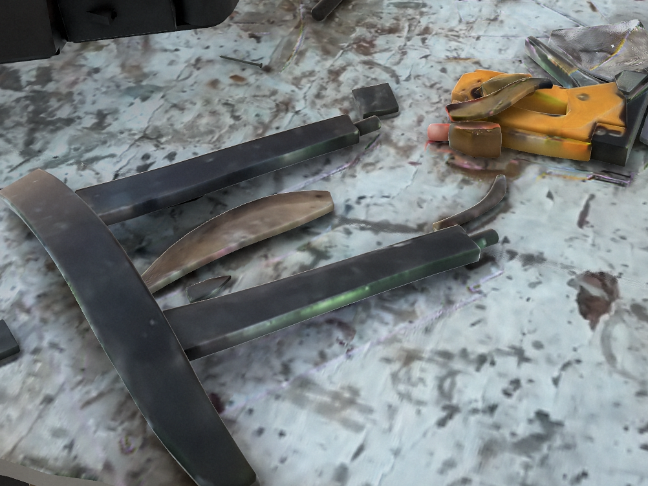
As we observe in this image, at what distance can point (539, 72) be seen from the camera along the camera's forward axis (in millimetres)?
1206

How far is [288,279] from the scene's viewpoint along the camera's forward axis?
96.6 cm

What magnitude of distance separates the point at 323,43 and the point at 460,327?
0.399 m

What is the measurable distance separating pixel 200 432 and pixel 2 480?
35.60 inches

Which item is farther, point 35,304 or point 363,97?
point 363,97

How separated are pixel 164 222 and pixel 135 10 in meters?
0.206

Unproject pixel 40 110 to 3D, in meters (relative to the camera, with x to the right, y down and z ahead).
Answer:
(-0.272, -0.126, 1.188)

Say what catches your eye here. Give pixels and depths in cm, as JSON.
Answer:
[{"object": "grey chip", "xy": [196, 291], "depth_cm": 100.5}, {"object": "dark grey scrap", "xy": [378, 98], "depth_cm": 117.2}]

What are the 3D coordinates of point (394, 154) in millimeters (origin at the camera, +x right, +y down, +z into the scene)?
(64, -80, 1125)

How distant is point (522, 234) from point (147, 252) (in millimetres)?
317

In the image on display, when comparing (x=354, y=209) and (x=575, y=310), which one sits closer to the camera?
(x=575, y=310)

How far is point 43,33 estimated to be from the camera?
3.588ft

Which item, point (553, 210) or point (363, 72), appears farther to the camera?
point (363, 72)

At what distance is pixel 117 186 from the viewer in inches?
41.37

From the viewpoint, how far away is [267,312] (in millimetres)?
939

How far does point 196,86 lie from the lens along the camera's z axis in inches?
47.53

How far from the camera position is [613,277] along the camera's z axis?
1008 mm

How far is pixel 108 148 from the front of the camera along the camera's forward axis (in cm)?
114.4
